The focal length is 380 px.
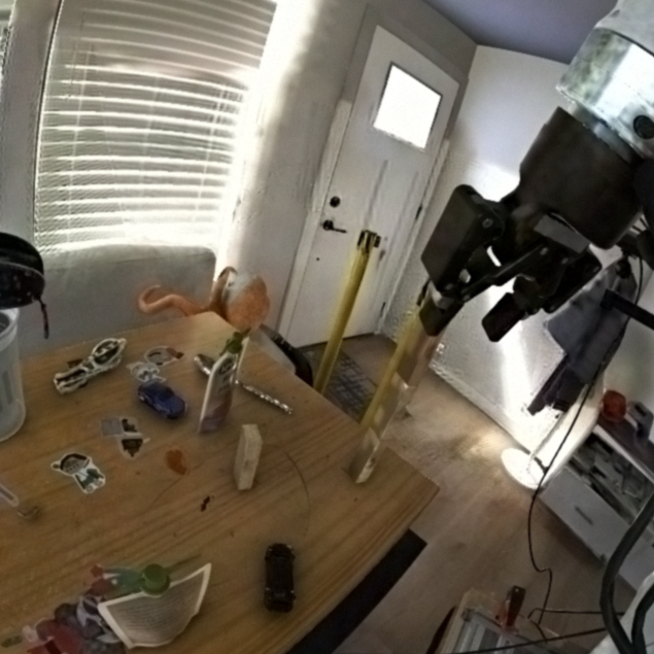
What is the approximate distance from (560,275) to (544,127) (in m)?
0.095

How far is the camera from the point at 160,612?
0.183 meters

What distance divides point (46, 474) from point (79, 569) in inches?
4.67

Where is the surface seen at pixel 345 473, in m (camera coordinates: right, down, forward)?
(0.024, 0.178, 0.445)

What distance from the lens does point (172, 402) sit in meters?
0.438

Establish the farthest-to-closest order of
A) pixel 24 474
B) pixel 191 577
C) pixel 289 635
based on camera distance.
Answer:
pixel 24 474, pixel 289 635, pixel 191 577

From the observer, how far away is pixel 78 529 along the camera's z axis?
0.268 meters

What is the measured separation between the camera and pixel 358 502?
0.410 meters

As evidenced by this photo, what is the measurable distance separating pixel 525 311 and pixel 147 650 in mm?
397

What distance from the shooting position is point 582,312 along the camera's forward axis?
1.764 metres

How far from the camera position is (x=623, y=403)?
1545mm

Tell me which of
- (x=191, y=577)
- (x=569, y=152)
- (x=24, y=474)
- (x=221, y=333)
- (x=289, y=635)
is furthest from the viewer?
(x=221, y=333)

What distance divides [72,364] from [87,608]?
0.353 meters

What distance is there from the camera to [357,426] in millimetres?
531

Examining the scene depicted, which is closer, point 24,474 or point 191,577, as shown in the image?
point 191,577

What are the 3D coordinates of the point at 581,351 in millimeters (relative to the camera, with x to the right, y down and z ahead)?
(1286, 86, 1650)

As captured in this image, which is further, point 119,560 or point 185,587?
point 119,560

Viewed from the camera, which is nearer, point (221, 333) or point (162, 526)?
point (162, 526)

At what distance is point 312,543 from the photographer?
0.344 metres

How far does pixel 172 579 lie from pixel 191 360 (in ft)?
1.121

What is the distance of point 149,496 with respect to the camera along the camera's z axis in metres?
0.331

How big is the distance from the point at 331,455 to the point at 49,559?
1.134ft

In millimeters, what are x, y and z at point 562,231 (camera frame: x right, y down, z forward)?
(139, -60, 194)
